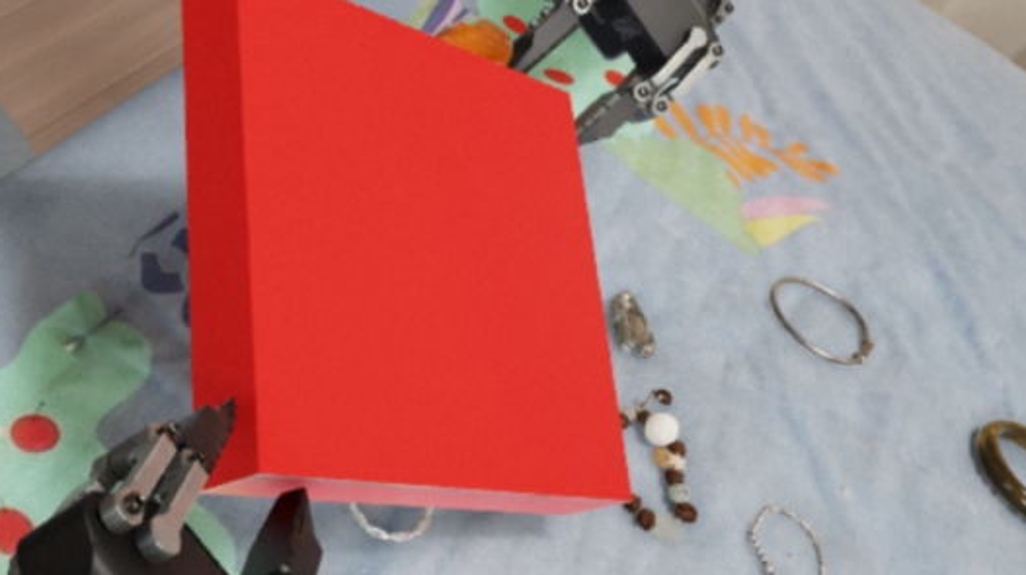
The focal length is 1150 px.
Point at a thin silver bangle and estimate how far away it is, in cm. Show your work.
Position in the image: (865, 328)
Edge pixels: (774, 282), (867, 357)
Span in the image = √((867 - 774)² + (357 - 282)²) = 119 px
Real span ≈ 7.2 cm
Distance = focal length × real span / span in the image = 1150 × 7.2 / 119 = 69.6 cm
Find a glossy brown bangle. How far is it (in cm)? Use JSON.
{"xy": [993, 433], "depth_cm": 70.0}
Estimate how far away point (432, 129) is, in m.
0.49
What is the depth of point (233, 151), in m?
0.42
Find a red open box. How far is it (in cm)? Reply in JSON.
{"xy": [385, 314], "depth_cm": 44.0}
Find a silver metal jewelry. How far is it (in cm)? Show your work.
Position in the image: (631, 320)
Edge pixels: (617, 294), (641, 354)
Span in the image = √((641 - 617)² + (354 - 294)²) = 65 px
Real span ≈ 3.9 cm
Distance = focal length × real span / span in the image = 1150 × 3.9 / 65 = 69.0 cm
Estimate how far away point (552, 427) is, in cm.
48.5
